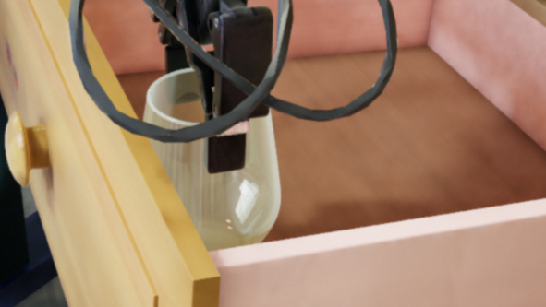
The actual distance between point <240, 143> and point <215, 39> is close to 77 millimeters.
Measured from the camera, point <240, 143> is 566 millimeters away.
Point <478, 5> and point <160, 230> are 560 millimeters apart.
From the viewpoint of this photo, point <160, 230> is 395 millimeters away.
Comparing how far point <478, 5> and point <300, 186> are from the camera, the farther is point <478, 5>.
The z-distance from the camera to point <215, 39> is 510 millimeters.
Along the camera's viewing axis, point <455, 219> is 434 millimeters out.
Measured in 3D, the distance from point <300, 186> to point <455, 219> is 319 millimeters.
